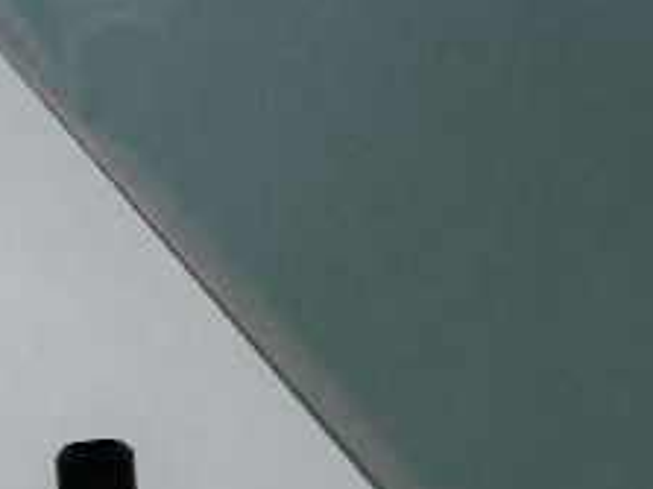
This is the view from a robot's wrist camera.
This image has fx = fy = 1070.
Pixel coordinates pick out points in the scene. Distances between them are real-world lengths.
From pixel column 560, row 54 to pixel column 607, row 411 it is 5 centimeters.
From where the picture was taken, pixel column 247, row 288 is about 16 centimeters away.
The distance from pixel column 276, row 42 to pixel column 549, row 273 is 5 centimeters.
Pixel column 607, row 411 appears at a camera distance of 16 centimeters.
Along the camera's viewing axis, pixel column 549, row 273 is 16 centimeters out.
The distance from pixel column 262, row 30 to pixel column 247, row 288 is 4 centimeters.
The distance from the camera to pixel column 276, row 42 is 16 centimeters.
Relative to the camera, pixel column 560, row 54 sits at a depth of 16 centimeters.
